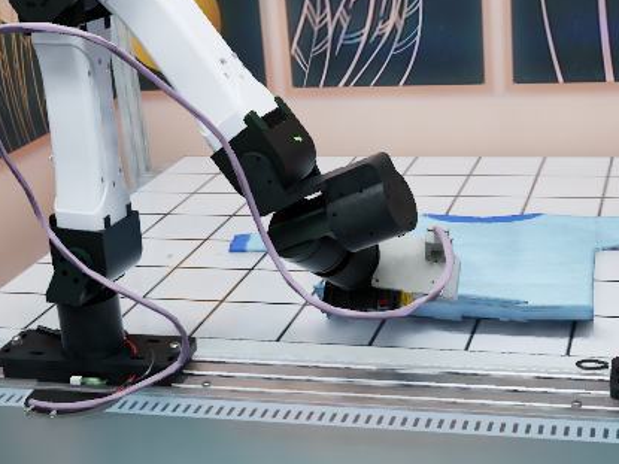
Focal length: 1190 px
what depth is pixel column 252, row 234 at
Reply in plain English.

It's about 61.6in away.

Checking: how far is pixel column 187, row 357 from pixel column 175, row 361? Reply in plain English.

It comes to 0.9in.

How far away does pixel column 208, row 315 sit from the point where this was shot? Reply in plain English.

I'd say 52.4in.

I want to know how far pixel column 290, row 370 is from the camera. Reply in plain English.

Somewhere near 46.5in.

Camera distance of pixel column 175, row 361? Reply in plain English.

Pixel column 175, row 361 sits about 45.9in away.

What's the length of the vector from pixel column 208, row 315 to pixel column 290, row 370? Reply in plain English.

Estimated: 7.2in.

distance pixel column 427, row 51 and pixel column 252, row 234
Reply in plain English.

Roughly 18.1in in a straight line.

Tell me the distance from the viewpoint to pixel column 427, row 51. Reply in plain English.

Somewhere near 71.8in.

